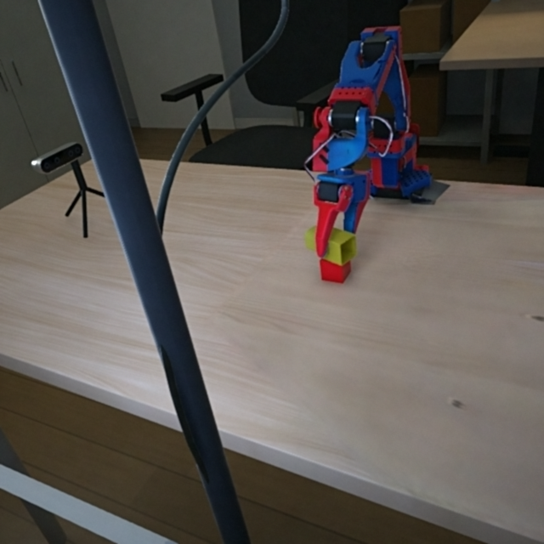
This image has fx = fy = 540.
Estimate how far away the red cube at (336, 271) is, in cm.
72.0
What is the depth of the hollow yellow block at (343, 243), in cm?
67.1
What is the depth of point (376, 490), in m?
0.449
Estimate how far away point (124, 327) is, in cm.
67.9
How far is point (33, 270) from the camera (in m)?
0.841
